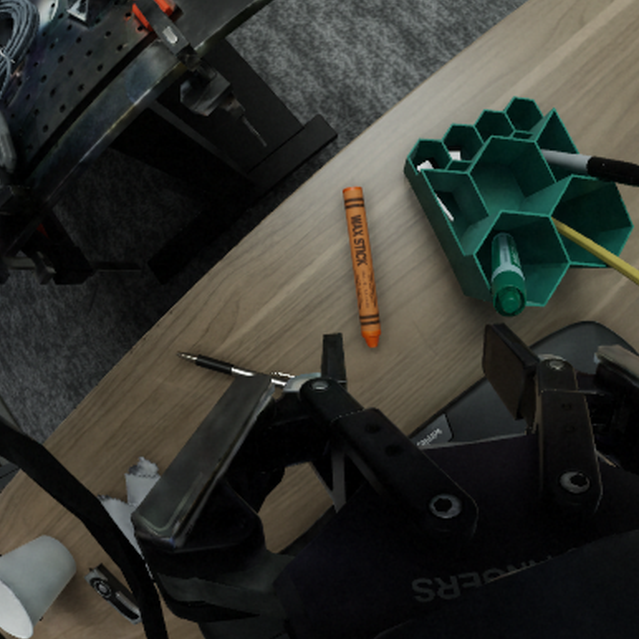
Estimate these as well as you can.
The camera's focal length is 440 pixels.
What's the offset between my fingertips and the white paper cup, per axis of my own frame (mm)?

331 millimeters to the left, then 277 millimeters down, then 33 millimeters forward

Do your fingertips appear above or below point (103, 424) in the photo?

above

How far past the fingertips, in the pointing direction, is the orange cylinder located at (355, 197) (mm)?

161 millimeters

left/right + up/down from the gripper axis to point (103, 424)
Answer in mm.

238 millimeters to the left, then 155 millimeters down

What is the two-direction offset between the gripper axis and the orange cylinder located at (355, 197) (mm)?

14 millimeters to the left, then 41 millimeters up

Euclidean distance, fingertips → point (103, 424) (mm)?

320 millimeters

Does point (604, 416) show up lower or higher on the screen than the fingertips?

lower

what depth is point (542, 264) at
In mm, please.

271 millimeters

